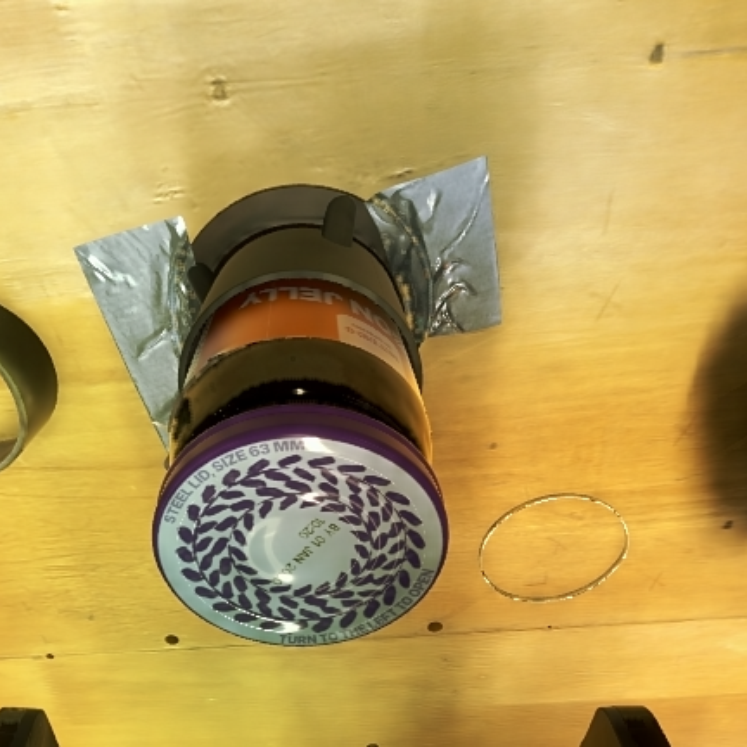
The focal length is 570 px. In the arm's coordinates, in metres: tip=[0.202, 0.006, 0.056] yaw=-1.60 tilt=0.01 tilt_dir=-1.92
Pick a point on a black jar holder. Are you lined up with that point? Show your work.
Black jar holder: pixel (338, 230)
Spot straight below the gripper: (314, 549)
Error right in the picture ~ 0.010 m
Error up in the picture ~ 0.042 m
Picture right, in the arm's axes = (cos(yaw), sin(yaw)) = (cos(-1.60), sin(-1.60)) = (-0.029, -1.000)
Picture up, in the arm's axes = (-sin(yaw), cos(yaw)) = (1.000, -0.029)
Move = error right * picture right + error up * picture up = 0.010 * (-0.029, -1.000) + 0.042 * (1.000, -0.029) = (0.042, -0.011) m
Goal = tip + move = (0.202, 0.006) + (0.042, -0.011) = (0.244, -0.005) m
Length of the move = sqrt(0.042**2 + (-0.011)**2) = 0.043 m
Lined up (within 0.02 m)? 0.043 >= 0.02, so no
